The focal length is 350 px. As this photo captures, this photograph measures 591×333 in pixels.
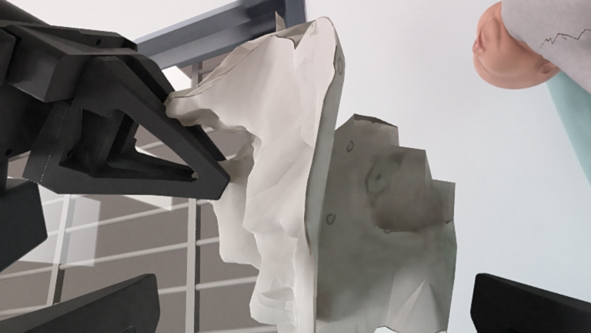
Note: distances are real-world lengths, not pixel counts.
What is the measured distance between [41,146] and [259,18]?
0.870 meters

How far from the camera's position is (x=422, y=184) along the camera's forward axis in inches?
6.61

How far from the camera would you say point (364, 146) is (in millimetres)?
182

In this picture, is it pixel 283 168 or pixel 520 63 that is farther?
pixel 520 63

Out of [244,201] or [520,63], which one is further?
[520,63]

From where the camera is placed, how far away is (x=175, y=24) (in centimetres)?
95.5

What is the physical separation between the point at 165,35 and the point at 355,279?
98.5 centimetres

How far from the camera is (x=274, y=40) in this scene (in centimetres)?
15.8

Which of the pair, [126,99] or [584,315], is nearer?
[584,315]

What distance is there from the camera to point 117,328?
0.254ft

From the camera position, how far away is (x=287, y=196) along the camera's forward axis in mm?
131

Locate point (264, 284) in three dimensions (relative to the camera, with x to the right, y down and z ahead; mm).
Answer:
(-11, 43, 129)

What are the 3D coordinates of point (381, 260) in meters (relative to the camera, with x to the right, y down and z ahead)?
(0.038, 0.042, 0.157)

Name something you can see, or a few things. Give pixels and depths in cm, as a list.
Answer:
- crumpled white cloth (321,188): 7.4 cm

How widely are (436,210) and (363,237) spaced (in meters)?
0.036

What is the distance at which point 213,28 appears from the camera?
95.6 cm

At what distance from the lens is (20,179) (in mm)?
208

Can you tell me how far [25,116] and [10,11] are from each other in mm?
47
